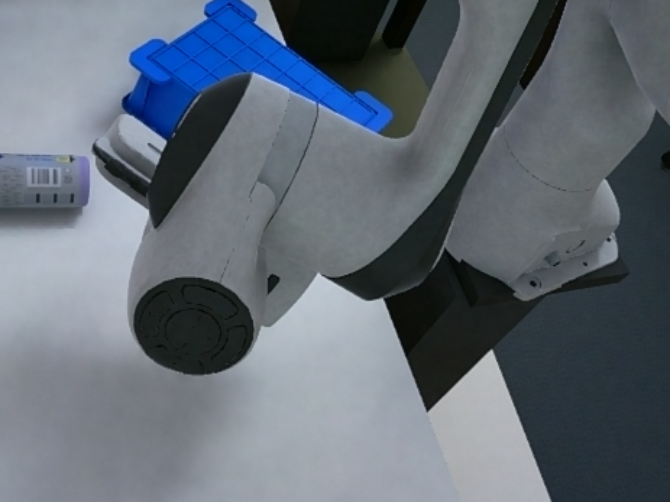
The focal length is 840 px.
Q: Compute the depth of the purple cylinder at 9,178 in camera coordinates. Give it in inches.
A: 29.2 inches
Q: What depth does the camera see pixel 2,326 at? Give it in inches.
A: 28.0 inches
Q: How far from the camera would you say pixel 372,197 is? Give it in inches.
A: 19.4 inches
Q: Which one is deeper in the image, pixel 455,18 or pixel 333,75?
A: Pixel 455,18
